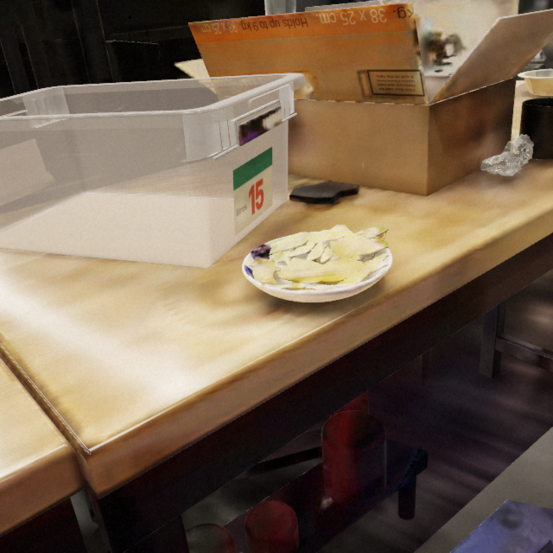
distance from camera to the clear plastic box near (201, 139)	51.9 cm.
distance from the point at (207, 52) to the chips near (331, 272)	54.4 cm.
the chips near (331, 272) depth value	50.1 cm.
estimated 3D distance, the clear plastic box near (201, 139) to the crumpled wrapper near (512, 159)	47.9 cm.
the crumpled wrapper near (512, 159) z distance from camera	78.6 cm.
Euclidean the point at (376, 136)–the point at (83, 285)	42.4 cm.
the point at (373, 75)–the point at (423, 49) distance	26.7 cm.
